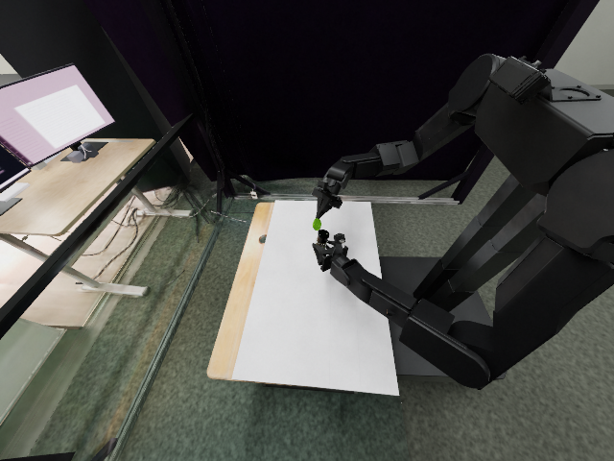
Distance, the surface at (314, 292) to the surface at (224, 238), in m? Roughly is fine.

My estimate is 1.2 m.

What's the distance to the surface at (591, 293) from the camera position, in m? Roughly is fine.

Around 0.3 m.

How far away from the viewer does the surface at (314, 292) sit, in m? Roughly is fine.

The depth is 0.8 m.

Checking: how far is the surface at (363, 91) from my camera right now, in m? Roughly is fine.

It's roughly 1.4 m from the lens.

